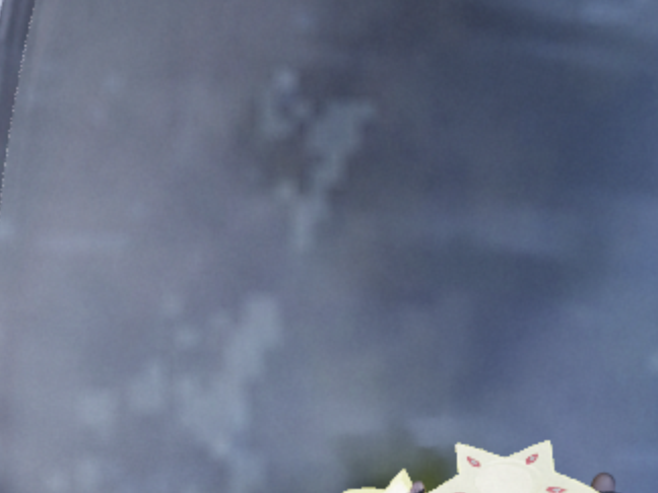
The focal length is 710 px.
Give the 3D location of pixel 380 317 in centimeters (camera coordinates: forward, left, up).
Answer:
(28.1, -2.0, -2.8)

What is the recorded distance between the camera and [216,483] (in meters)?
0.31

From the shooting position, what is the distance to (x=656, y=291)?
255 mm

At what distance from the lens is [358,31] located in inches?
10.70

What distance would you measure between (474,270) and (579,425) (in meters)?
0.08

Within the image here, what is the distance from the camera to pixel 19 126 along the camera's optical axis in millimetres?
312

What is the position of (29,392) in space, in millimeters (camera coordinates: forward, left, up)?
(326, 147, -74)

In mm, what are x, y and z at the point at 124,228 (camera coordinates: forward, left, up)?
(304, 89, 6)

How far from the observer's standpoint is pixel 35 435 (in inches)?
12.93

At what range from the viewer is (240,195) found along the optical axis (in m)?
0.29

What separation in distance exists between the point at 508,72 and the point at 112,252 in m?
0.18

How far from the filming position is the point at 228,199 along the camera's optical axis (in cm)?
29.1

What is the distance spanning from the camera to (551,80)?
0.26 metres

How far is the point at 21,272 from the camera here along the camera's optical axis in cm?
32.0
